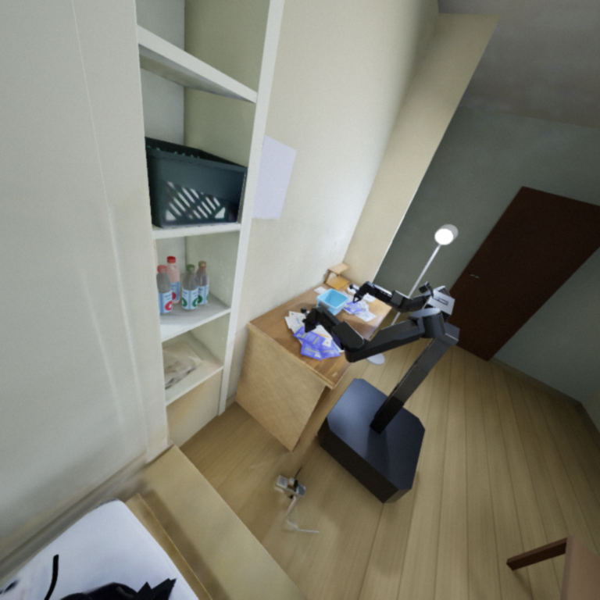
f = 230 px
- Estimate the true distance between the wooden desk stand seen at (337, 283) and the point at (264, 507). (in metres) Format: JSON
- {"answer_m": 1.67}
- Let me know how far beyond the point at (264, 520) the wooden desk stand seen at (337, 283) sits along the viewing direction. (in metres) Format: JSON
- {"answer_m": 0.91}
- How do the point at (439, 518) and the point at (325, 571) compare, which is closer to the camera? Format: JSON
- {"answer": "point at (325, 571)"}
- Tell me how far into the scene the point at (281, 450) sits, measured from the camera. (in metres) Format: JSON
- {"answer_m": 1.58}
